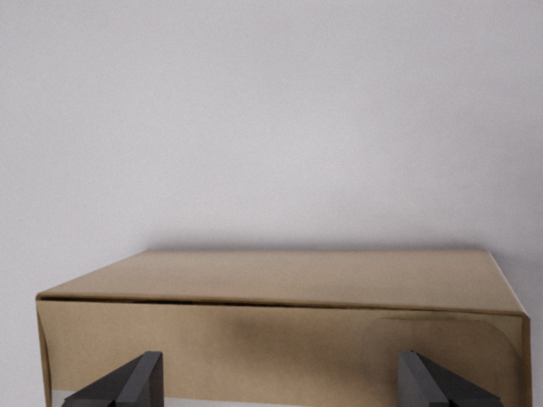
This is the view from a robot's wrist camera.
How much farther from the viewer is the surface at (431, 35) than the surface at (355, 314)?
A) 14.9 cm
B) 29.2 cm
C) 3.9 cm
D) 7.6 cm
D)

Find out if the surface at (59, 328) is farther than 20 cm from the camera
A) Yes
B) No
A)

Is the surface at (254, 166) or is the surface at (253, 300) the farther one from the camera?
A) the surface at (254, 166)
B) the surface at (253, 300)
A)

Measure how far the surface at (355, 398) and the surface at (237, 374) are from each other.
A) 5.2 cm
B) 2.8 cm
A)

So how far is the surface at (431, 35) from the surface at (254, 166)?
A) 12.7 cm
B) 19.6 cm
A)

